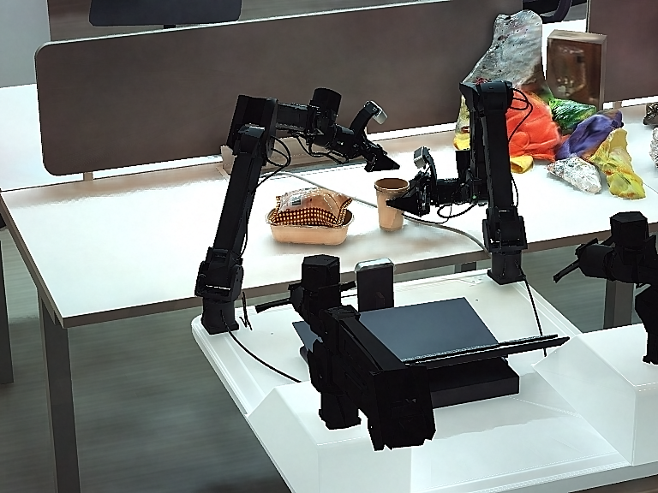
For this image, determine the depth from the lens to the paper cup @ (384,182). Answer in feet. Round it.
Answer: Estimated at 12ft.
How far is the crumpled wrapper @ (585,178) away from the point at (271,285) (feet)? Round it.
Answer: Roughly 3ft in a straight line.
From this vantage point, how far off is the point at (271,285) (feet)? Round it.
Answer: Close to 11ft.
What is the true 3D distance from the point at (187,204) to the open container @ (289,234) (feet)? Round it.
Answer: That's roughly 1ft.
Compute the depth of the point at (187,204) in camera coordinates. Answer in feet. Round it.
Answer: About 13ft from the camera.
